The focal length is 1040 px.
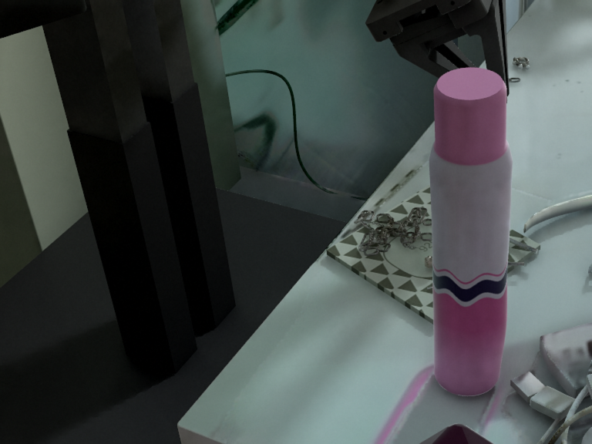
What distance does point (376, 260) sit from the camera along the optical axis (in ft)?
2.074

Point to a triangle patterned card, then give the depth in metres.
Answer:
[404,267], 0.624 metres

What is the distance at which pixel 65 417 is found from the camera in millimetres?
1293

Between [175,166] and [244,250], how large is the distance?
307mm

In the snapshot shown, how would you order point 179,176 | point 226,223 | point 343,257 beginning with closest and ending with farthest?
point 343,257 < point 179,176 < point 226,223

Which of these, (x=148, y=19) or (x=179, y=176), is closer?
(x=148, y=19)

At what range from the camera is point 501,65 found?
0.649 m

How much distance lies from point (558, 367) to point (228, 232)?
1058 mm

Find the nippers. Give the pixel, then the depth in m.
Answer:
(572, 204), 0.651 m

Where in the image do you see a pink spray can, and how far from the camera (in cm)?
[480, 324], 51.1 cm

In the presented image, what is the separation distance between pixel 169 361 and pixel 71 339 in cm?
16.7

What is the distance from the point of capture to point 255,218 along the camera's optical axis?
1.591 metres

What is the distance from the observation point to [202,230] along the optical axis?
1.310 metres

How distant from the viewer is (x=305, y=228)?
1558mm

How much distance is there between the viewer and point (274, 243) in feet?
5.042

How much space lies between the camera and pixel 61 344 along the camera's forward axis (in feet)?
4.604

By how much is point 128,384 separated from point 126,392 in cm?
1.5

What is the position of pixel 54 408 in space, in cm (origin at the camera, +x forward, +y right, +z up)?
(130.8, -30.4, -23.4)

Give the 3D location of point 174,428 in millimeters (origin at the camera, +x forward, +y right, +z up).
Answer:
(1262, -147, -250)
